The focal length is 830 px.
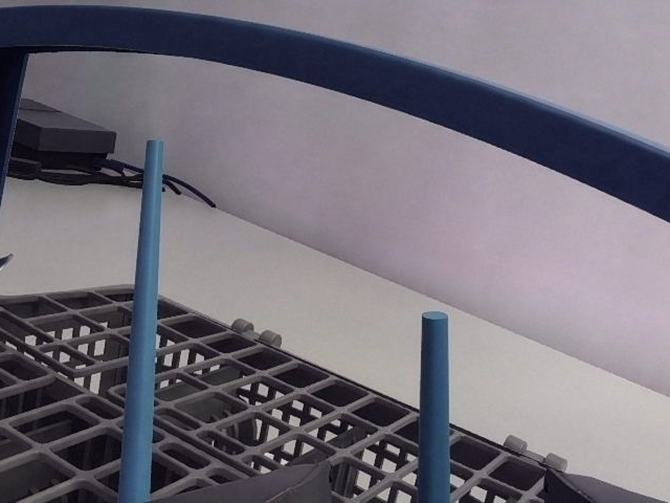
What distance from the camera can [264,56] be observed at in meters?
0.165

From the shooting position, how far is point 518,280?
0.781 metres

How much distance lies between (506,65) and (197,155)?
1.508ft

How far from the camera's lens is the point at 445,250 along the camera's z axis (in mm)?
834

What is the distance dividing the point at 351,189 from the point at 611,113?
0.987ft

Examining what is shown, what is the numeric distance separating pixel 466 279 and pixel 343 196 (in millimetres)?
180

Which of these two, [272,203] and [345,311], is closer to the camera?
[345,311]

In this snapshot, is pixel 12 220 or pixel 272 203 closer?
pixel 12 220

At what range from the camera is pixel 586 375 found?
0.686 metres

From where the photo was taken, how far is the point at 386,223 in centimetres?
88.2

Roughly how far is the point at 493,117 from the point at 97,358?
20.4 centimetres

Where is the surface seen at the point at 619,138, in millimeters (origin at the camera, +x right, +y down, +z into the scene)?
(44, -18, 129)

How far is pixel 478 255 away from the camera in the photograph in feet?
2.652

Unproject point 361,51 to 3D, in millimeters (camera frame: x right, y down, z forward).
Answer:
(5, -37, 153)

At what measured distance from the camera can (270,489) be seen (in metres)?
0.087

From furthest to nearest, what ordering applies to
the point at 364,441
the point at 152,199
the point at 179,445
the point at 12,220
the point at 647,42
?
the point at 12,220 > the point at 647,42 > the point at 364,441 > the point at 179,445 > the point at 152,199

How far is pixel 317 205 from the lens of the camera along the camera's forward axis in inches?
37.27
